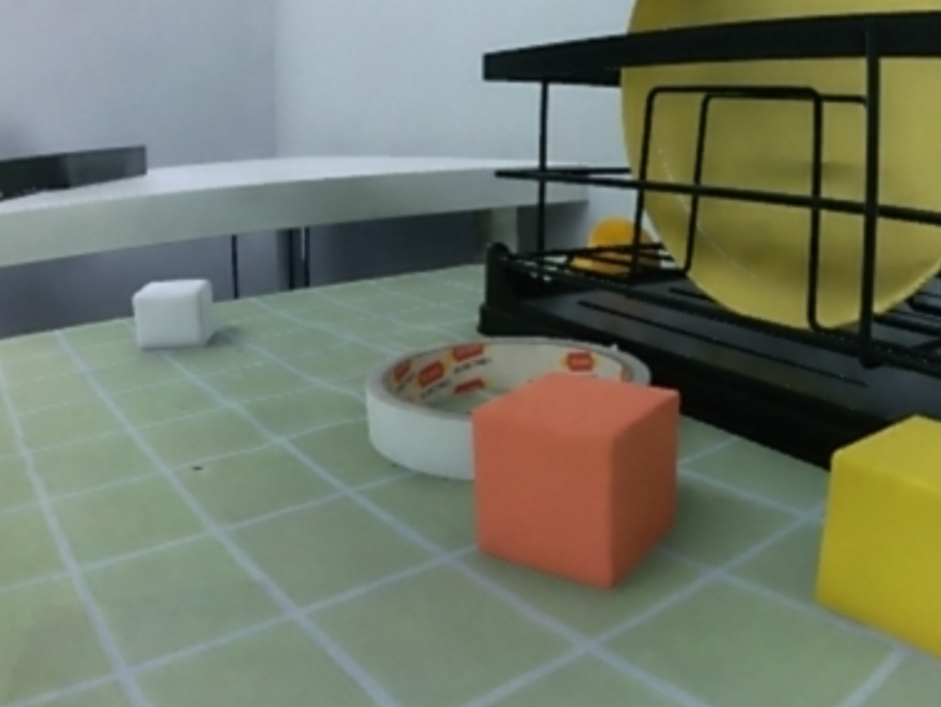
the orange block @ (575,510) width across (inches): 1.9
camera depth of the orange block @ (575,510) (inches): 6.7
